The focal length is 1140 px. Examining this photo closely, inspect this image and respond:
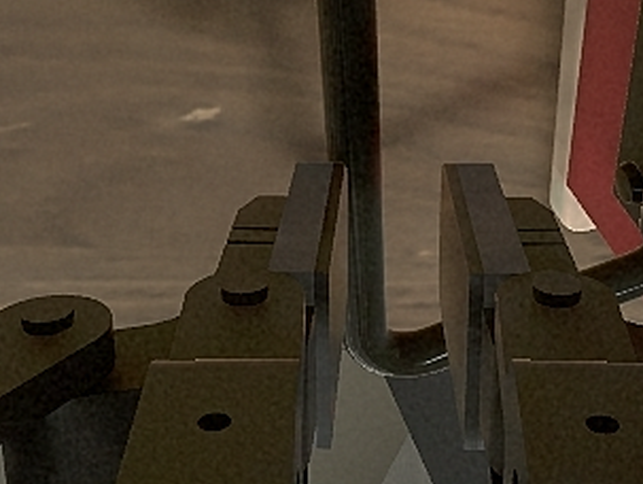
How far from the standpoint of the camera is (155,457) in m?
0.082

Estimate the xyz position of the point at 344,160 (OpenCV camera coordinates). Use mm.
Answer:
(3, -11, 157)

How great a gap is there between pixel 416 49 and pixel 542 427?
0.460 feet

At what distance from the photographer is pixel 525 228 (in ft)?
0.465

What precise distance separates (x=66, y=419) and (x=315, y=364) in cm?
2.8

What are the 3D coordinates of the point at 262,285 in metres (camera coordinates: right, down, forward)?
(-0.006, 0.004, 0.114)

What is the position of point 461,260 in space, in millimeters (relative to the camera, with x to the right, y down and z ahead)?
(16, 2, 130)

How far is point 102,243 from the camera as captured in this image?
22.5 centimetres

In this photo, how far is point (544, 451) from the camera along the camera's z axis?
0.269 feet

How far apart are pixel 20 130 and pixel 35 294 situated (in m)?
0.041

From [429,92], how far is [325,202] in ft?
0.297

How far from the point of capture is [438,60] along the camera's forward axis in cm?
21.9

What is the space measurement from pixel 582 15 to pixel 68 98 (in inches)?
3.77

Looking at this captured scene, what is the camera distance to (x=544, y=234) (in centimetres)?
14.0

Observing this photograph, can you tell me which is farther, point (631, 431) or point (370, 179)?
point (370, 179)

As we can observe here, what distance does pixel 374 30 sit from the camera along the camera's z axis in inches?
5.64

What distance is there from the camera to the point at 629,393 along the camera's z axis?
88 millimetres

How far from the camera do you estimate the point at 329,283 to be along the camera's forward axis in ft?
0.408

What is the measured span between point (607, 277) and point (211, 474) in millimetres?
124
